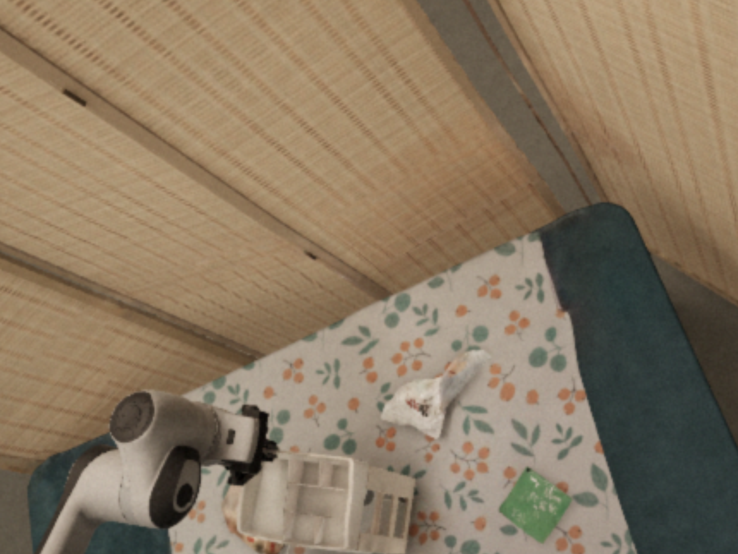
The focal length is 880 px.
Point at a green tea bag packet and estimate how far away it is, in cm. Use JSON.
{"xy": [538, 506], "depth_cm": 147.5}
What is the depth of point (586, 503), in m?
1.453
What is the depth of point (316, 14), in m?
1.156
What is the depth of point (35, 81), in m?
1.120
